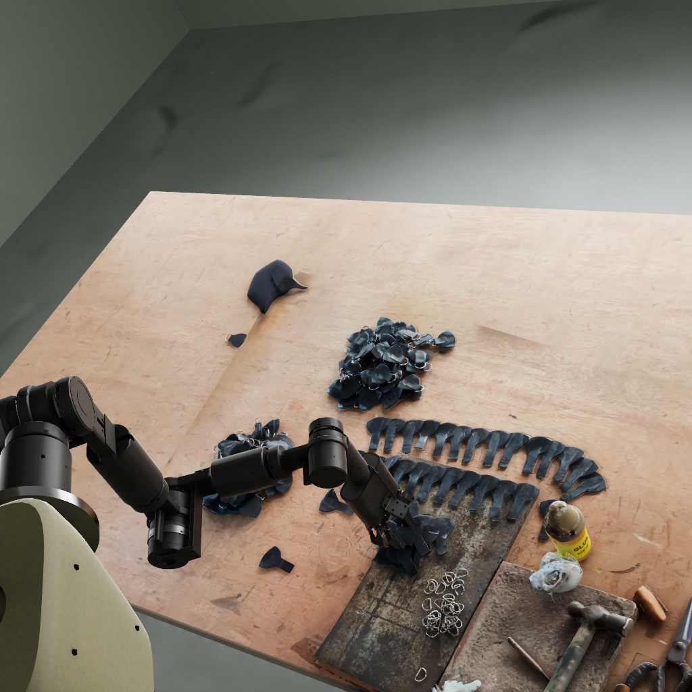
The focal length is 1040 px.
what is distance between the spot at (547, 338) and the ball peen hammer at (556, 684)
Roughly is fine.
about 0.8 meters

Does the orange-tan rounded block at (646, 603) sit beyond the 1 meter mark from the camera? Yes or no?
yes

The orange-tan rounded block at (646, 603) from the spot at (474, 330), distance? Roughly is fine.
about 0.8 meters

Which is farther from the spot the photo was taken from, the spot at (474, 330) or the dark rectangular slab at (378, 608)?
the spot at (474, 330)

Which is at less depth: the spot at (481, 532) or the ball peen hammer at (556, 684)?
the ball peen hammer at (556, 684)

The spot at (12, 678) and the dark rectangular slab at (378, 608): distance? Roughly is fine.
about 1.0 meters

